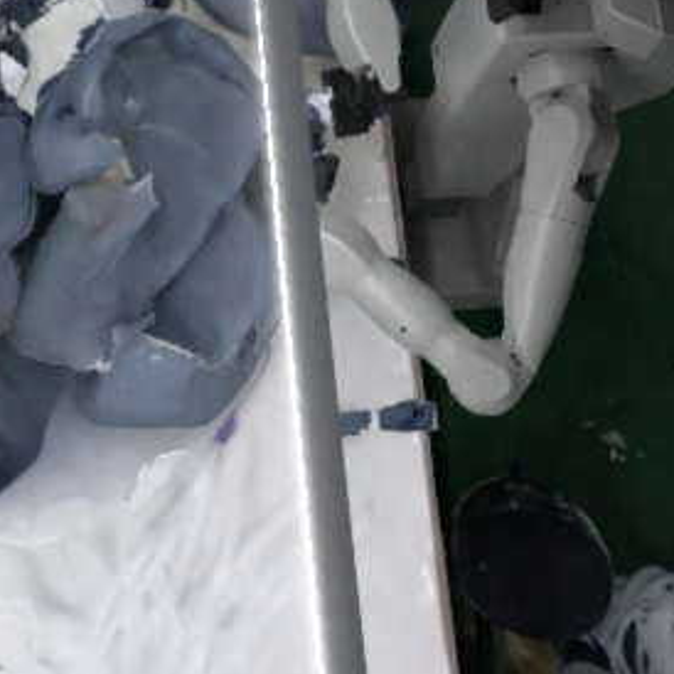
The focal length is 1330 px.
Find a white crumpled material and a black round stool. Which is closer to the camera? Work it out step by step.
White crumpled material: pixel (92, 635), depth: about 238.3 cm
Black round stool: pixel (554, 542), depth: about 277.7 cm
Depths: 238.3 < 277.7
Answer: white crumpled material
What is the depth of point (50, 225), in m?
2.387
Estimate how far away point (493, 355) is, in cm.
215.9
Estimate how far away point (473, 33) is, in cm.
225.2
